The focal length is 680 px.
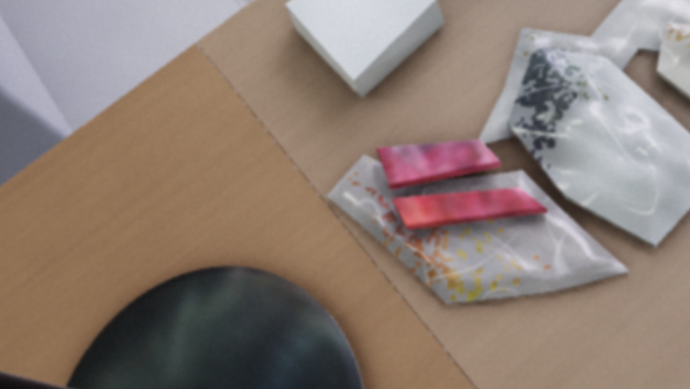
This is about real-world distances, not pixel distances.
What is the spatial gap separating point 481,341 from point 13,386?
25.3 cm

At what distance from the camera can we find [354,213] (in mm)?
477

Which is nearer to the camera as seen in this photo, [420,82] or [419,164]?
[419,164]

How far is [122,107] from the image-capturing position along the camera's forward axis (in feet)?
1.877

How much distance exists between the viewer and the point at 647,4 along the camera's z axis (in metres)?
0.472

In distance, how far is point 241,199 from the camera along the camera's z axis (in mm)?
510

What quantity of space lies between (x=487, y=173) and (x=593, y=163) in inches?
2.92

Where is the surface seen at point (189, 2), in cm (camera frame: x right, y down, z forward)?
(-32.0, -40.1, 143.9)

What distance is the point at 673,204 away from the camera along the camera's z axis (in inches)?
16.26

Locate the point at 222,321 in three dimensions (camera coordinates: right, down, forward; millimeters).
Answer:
(-75, 79, 457)

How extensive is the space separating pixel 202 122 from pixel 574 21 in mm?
297

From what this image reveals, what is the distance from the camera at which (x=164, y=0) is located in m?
1.458

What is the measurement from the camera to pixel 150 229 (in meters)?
0.520

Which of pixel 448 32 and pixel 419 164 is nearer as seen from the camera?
pixel 419 164

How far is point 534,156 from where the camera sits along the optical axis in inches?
17.63

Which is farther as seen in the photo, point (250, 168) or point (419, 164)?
point (250, 168)

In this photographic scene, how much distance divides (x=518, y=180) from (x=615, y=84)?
9.5cm
